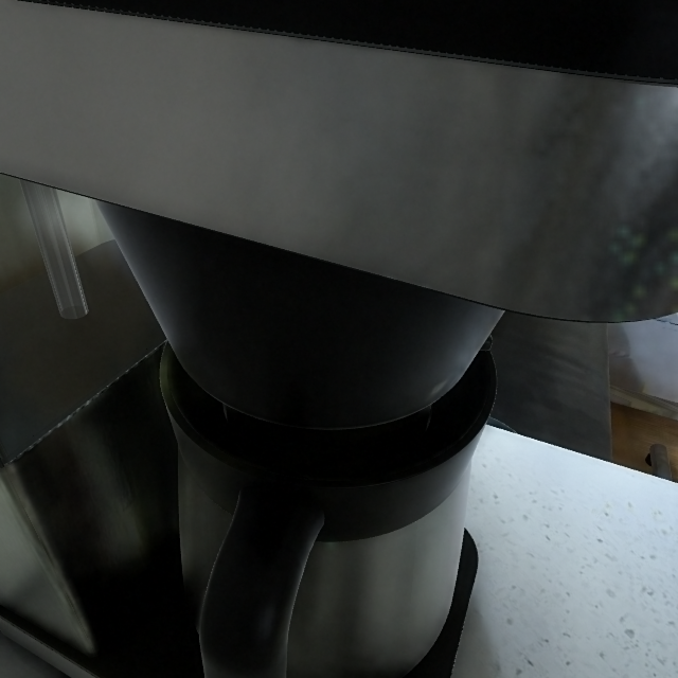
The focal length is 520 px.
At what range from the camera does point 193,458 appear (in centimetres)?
18.2

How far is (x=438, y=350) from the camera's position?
13.1 cm

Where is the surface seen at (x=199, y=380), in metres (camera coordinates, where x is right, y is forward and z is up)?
(-0.041, 0.154, -0.012)

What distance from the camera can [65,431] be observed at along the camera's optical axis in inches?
7.82

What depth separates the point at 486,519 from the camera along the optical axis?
395 millimetres

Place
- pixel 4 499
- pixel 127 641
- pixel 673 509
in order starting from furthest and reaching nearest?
pixel 673 509, pixel 127 641, pixel 4 499

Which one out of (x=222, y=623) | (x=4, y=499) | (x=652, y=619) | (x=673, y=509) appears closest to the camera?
(x=222, y=623)

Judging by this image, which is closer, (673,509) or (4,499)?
(4,499)

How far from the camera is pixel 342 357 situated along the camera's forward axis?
0.12 metres

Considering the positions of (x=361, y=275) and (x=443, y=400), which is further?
(x=443, y=400)

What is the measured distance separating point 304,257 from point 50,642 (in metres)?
0.29

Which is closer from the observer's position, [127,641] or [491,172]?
[491,172]

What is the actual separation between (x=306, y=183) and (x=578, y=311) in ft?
0.12

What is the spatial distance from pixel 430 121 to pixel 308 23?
17 mm

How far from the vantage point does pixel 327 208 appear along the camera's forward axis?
0.217 ft

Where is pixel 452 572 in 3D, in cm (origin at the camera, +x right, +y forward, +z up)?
(5.4, 24.5, -11.0)

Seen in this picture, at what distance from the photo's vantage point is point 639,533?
393 mm

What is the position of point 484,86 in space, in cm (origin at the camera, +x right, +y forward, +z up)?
(1.4, 5.2, 2.5)

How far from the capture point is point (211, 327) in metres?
0.12

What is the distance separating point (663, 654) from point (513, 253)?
38.3 cm

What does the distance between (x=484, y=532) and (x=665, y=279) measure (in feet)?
1.20

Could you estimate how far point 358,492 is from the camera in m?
0.16

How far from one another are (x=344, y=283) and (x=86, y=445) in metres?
0.16
